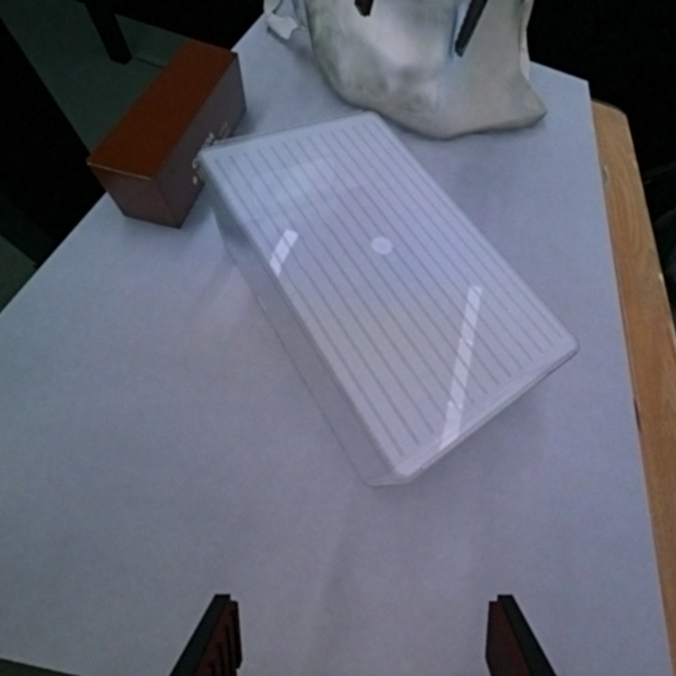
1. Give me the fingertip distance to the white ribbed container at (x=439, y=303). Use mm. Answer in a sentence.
The white ribbed container at (x=439, y=303) sits 148 mm from the gripper's fingertips.
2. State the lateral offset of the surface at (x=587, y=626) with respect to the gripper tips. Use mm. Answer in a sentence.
The lateral shift required before the jaws line up with the surface at (x=587, y=626) is 144 mm to the right.
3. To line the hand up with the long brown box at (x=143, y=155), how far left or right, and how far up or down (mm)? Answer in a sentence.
For the TCP to aim directly at the long brown box at (x=143, y=155), the required in-plane correction is 164 mm to the left and 198 mm up.
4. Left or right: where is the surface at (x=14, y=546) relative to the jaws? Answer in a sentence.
Relative to the end effector, the surface at (x=14, y=546) falls on the left.
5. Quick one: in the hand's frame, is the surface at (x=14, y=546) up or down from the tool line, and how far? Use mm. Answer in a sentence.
The up/down offset of the surface at (x=14, y=546) from the tool axis, in gripper coordinates, is 38 mm down.
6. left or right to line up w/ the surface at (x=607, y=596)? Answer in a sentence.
The surface at (x=607, y=596) is positioned to the gripper's right.
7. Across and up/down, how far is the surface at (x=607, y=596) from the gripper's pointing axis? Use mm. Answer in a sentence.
The sideways and vertical offset from the gripper's axis to the surface at (x=607, y=596) is 164 mm to the right and 104 mm down.
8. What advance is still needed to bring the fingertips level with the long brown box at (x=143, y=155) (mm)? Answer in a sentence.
The along-axis distance from the fingertips to the long brown box at (x=143, y=155) works out to 162 mm.
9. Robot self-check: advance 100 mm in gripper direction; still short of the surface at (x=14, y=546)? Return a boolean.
False
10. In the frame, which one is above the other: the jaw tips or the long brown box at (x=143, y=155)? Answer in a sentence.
In the frame, the long brown box at (x=143, y=155) is above the jaw tips.
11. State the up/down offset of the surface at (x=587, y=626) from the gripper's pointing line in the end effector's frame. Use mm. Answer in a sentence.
To line the gripper up with the surface at (x=587, y=626) in its own frame, it must move 115 mm down.
